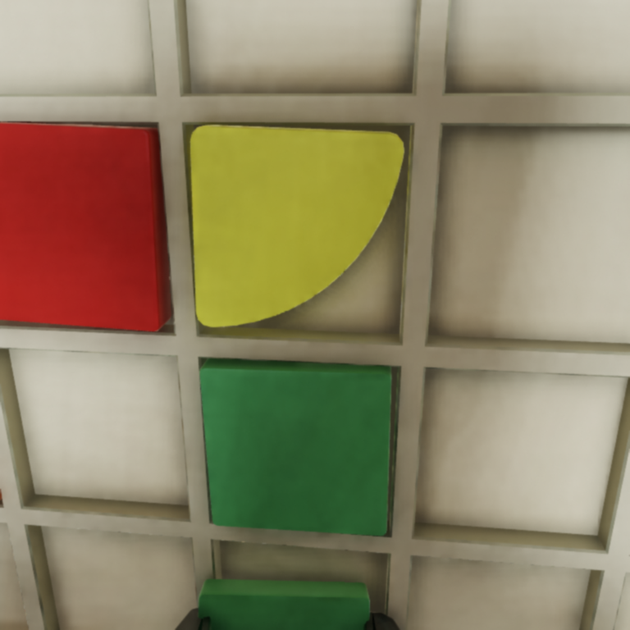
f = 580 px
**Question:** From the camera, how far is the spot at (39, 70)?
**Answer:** ~7.1 cm.

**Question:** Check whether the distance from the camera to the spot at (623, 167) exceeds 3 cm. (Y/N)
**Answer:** Y.

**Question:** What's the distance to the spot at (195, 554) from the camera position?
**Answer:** ~8.8 cm.

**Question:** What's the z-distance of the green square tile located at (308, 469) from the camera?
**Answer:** ~7.9 cm.

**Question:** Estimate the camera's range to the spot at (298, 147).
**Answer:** ~6.5 cm.

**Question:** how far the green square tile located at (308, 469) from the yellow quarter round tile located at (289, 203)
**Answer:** ~3.6 cm.

